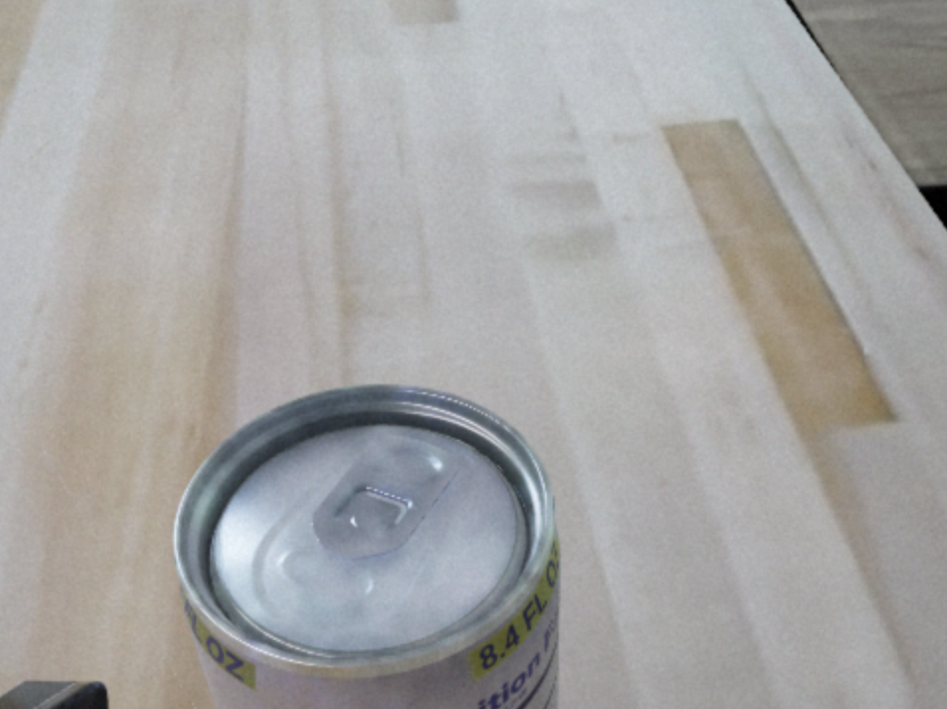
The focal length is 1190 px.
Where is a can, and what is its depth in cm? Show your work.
Position in the image: (308, 632)
Edge pixels: (196, 651), (558, 651)
Size in pixels = 558 - 196 = 362 px
True size ≈ 4.9 cm
Depth = focal length · true size / size in pixels = 1190 · 4.9 / 362 = 16.1 cm
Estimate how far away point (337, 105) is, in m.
0.509
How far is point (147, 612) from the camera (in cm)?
31.6
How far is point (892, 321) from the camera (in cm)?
40.2
